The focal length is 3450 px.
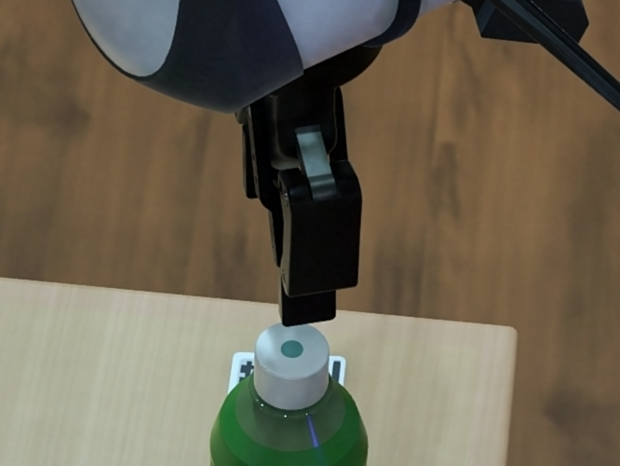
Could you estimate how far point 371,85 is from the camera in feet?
7.799

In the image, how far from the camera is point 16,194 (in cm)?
230.2

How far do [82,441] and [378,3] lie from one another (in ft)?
1.834

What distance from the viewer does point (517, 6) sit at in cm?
107.0

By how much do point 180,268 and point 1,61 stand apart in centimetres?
22.5

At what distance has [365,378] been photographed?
162.8cm

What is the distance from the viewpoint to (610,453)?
7.118 ft

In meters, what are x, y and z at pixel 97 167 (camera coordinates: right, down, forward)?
(-0.143, -0.044, 2.320)

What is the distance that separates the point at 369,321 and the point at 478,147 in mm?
701

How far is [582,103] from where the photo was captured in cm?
237.0

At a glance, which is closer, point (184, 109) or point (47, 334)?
point (47, 334)

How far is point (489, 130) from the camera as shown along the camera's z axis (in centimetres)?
235.2

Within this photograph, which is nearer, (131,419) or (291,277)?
(291,277)

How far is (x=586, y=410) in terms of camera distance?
2192mm

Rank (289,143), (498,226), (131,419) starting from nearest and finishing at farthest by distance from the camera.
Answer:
(289,143)
(131,419)
(498,226)

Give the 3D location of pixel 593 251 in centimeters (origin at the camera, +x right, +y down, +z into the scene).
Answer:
(18.8, 1.2, 228.1)

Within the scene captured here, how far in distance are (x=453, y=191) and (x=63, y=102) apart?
0.904 feet

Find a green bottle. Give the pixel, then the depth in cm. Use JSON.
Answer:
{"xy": [312, 465], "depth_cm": 138.5}
